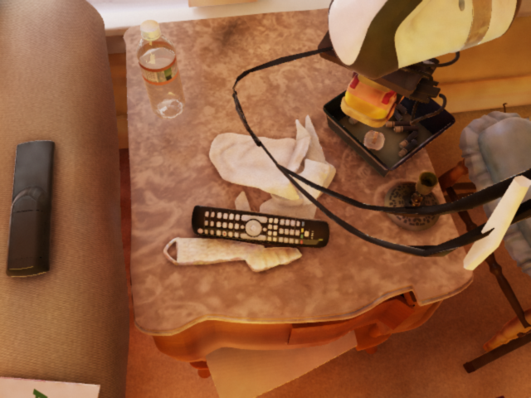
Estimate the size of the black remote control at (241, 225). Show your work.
Real size ≈ 21.8 cm
Edge pixels: (191, 219), (329, 236)
Size in the image = √((329 − 191)² + (236 − 219)²) = 139 px
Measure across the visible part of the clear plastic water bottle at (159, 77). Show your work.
Real size ≈ 6.2 cm
Edge pixels: (143, 81), (179, 73)
Size in the image = √((179 − 143)² + (81 − 73)²) = 37 px
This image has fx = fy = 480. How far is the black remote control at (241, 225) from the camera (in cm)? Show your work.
Distance = focal length × real size ÷ size in the image = 480 × 21.8 ÷ 139 = 75.3 cm
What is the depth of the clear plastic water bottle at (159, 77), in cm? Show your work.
Distance = focal length × real size ÷ size in the image = 480 × 6.2 ÷ 37 = 80.4 cm
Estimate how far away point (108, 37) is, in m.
1.15
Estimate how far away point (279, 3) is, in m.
1.12
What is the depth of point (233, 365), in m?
1.03
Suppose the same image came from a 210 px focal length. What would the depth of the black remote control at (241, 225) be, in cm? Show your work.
Distance = focal length × real size ÷ size in the image = 210 × 21.8 ÷ 139 = 32.9 cm
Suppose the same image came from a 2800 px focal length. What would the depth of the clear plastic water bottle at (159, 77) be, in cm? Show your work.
Distance = focal length × real size ÷ size in the image = 2800 × 6.2 ÷ 37 = 469.2 cm
